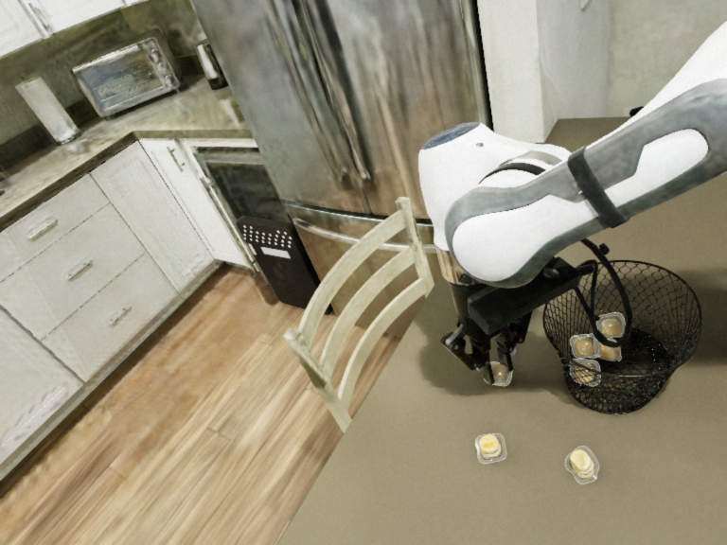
Seen from the camera, the drawer at (31, 237) lies further off than the spot at pixel (440, 16) by about 915 mm.
In camera coordinates, the spot at pixel (632, 200) has a depth of 355 mm.
Measured from the camera, the spot at pixel (627, 253) sits behind the black wire mesh basket at (685, 358) by 272 mm.
The estimated depth of the wooden chair at (318, 376) from the camera is 915 mm.
The camera sees the spot at pixel (397, 75) at a depth of 1172 mm.
The spot at pixel (224, 430) sits deeper in the scene than the spot at pixel (557, 27), by 866 mm.
